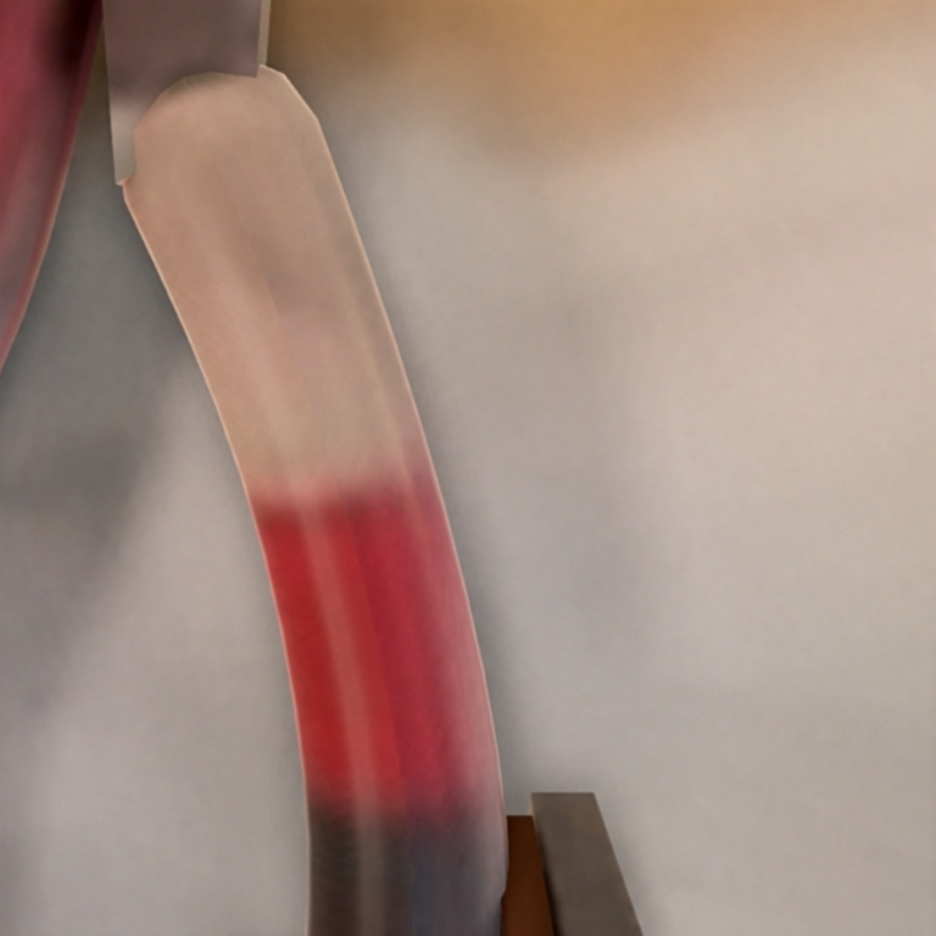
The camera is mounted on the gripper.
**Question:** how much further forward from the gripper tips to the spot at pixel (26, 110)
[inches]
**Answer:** Roughly 0.3 in.

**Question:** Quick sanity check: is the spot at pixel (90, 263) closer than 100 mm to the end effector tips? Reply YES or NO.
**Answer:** YES

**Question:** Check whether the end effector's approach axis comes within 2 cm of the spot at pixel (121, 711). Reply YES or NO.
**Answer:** YES

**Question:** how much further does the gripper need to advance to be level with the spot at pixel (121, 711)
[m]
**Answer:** Approx. 0.010 m.

